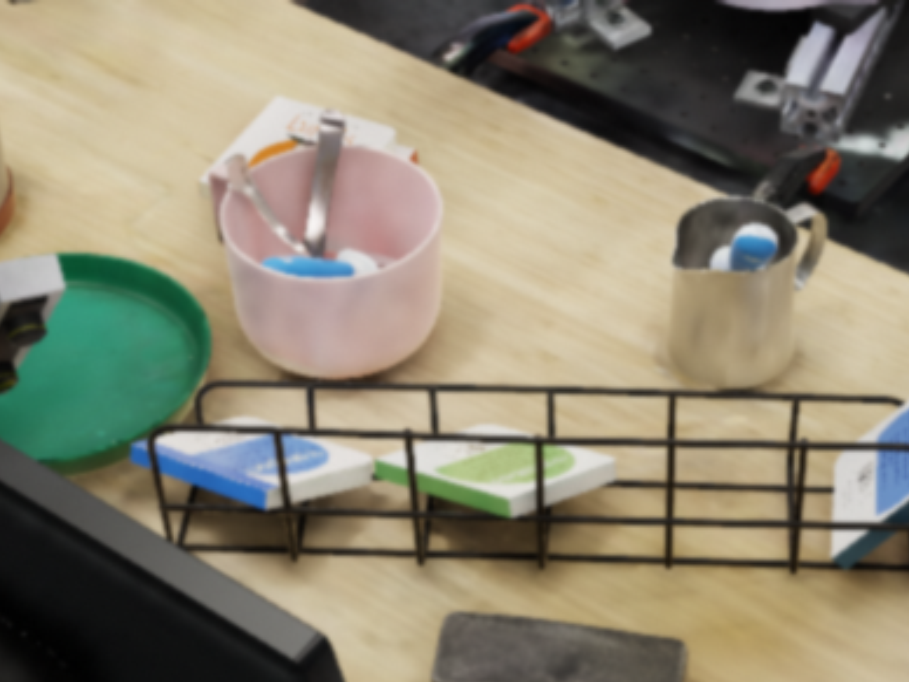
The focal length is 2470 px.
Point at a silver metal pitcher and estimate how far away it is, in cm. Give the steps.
Pixel: (713, 341)
Edges: (735, 388), (754, 199)
Size in the image = sqrt((754 - 735)**2 + (388 - 199)**2) = 190 px
Real size ~ 10.9 cm
Depth = focal length * real size / size in the image = 2470 * 10.9 / 190 = 141.7 cm
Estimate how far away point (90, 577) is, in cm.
68.7
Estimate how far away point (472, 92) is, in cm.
163.2
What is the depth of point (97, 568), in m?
0.676
